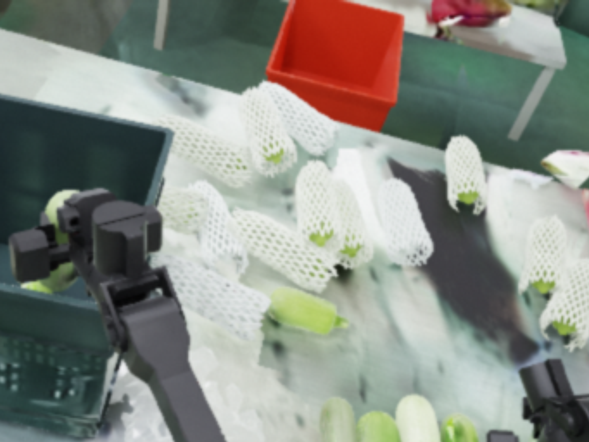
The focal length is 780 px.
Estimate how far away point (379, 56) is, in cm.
268.4
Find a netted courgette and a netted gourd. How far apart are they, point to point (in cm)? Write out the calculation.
Netted courgette: at (465, 189), depth ≈ 177.6 cm
Netted gourd: at (213, 154), depth ≈ 166.2 cm
Offset in the image plane ≈ 58.4 cm
Depth offset = 177.6 − 166.2 = 11.4 cm
Distance = √(offset in the image plane² + depth offset²) = √(58.4² + 11.4²) = 59.5 cm
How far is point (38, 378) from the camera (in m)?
1.151
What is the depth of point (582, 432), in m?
0.976
